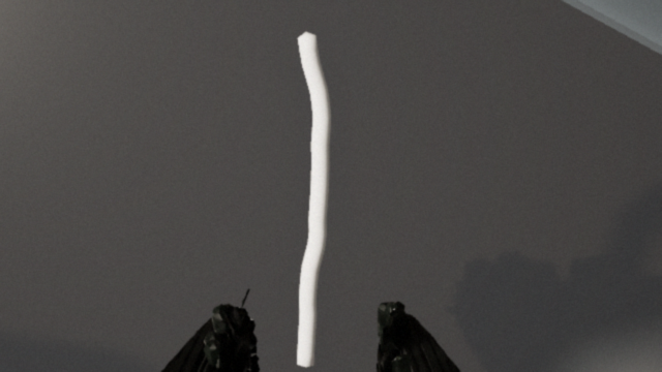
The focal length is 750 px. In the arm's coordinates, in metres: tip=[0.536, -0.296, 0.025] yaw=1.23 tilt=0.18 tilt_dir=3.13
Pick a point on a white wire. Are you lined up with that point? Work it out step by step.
White wire: pixel (316, 231)
Where the gripper would land: (326, 250)
Gap right in the image ≈ -0.002 m
Gap up in the image ≈ 0.005 m
Image right, in the arm's axes = (cos(yaw), sin(yaw)) = (cos(1.23), sin(1.23)) = (0.334, 0.942)
Image up, in the arm's axes = (-sin(yaw), cos(yaw)) = (-0.942, 0.334)
Move = gap right * image right + gap up * image up = -0.002 * (0.334, 0.942) + 0.005 * (-0.942, 0.334) = (-0.005, 0.000) m
Goal = tip + move = (0.536, -0.296) + (-0.005, 0.000) = (0.531, -0.296) m
Distance to move = sqrt((-0.005)^2 + 0.000^2) = 0.005 m
Lined up (within 0.02 m)? 0.005 < 0.02, so yes
